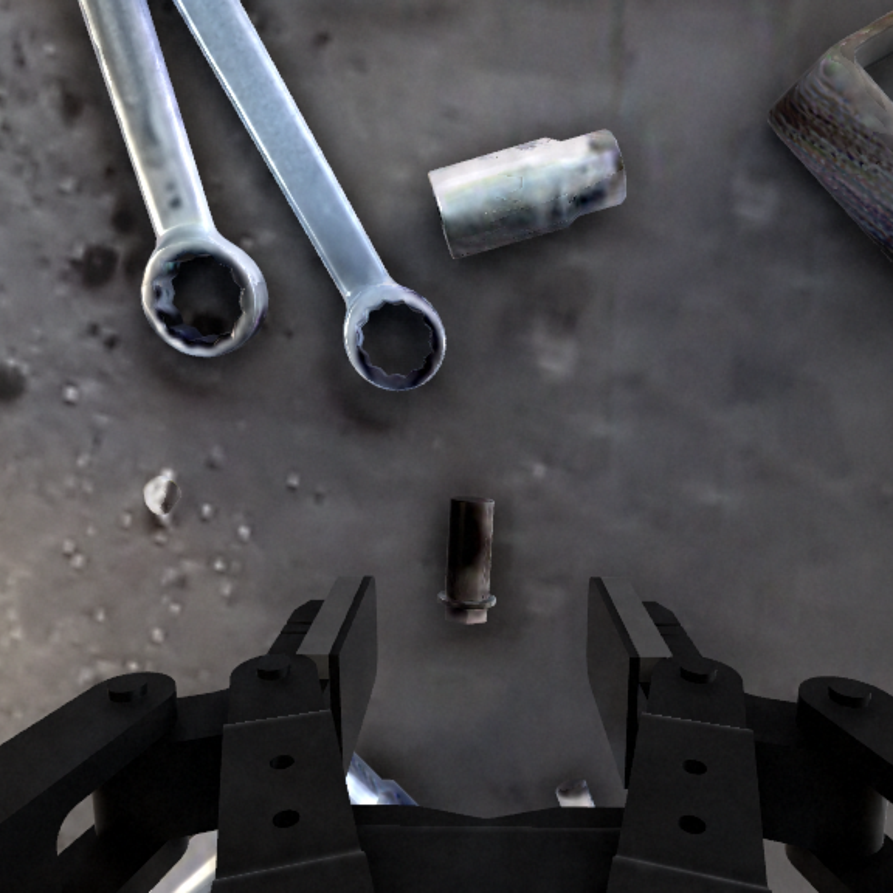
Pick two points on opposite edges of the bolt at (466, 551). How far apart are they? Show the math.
Actual size ≈ 3.1 cm
Opposite edges: (466, 496), (466, 624)
Size in pixels = 624 − 496 = 128 px
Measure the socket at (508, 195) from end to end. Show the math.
Actual size ≈ 4.3 cm
Opposite edges: (438, 216), (622, 163)
Size in pixels = √((622 − 438)² + (216 − 163)²) = 191 px
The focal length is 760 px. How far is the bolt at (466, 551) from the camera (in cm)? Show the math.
Distance from the camera = focal length × actual size / size in pixels = 760 × 3.1 / 128 = 18.4 cm
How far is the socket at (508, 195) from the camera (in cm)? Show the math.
Distance from the camera = focal length × actual size / size in pixels = 760 × 4.3 / 191 = 17.1 cm
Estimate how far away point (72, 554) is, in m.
0.199
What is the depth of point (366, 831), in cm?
7.7
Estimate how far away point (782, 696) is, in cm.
20.0
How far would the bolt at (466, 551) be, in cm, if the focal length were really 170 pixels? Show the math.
Distance from the camera = focal length × actual size / size in pixels = 170 × 3.1 / 128 = 4.1 cm
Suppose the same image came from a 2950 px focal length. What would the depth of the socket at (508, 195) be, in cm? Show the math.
Distance from the camera = focal length × actual size / size in pixels = 2950 × 4.3 / 191 = 66.4 cm
